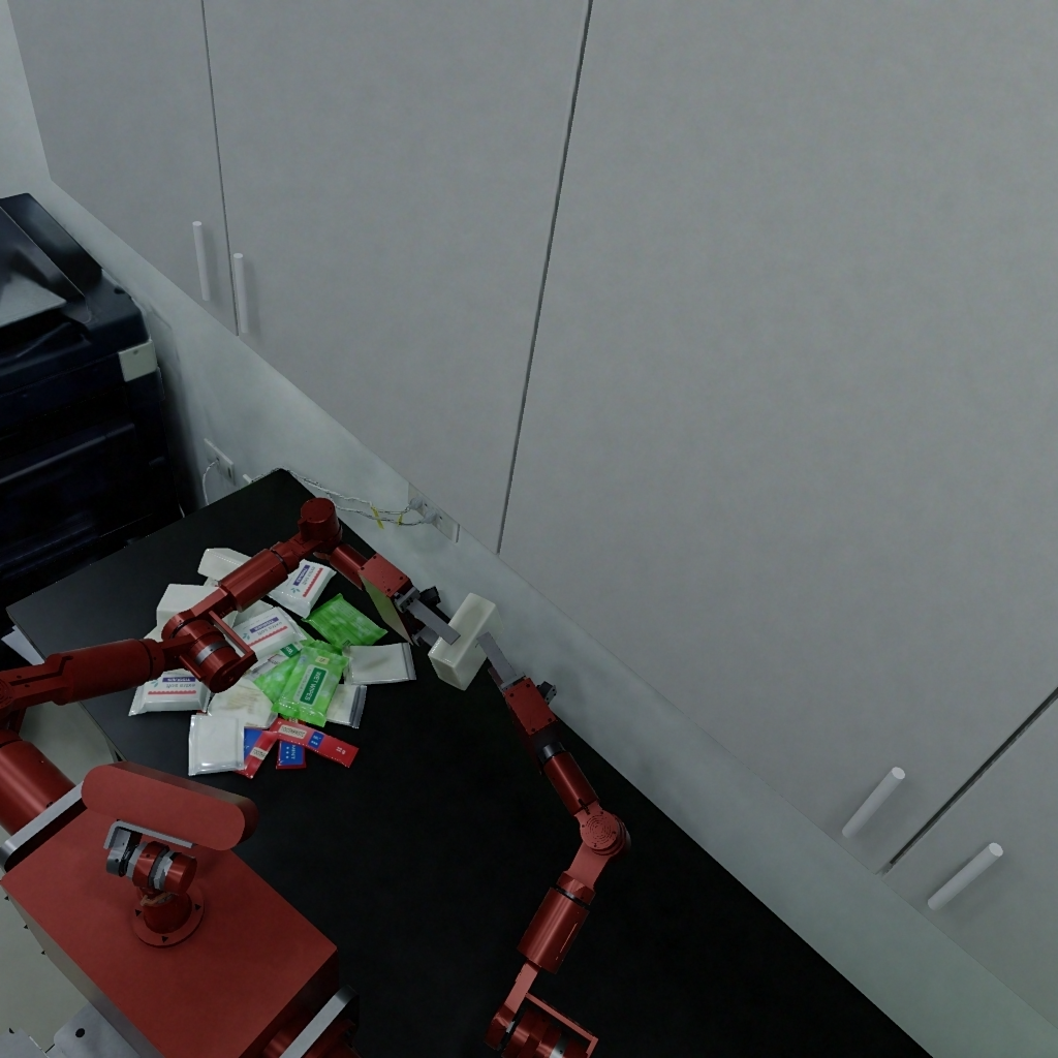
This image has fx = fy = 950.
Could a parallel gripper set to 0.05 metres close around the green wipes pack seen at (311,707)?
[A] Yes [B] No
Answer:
[B] No
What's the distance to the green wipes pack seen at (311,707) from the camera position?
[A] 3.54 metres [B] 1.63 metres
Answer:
[B] 1.63 metres
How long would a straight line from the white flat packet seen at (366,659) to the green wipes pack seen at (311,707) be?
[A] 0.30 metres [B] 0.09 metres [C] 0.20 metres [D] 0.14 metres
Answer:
[D] 0.14 metres
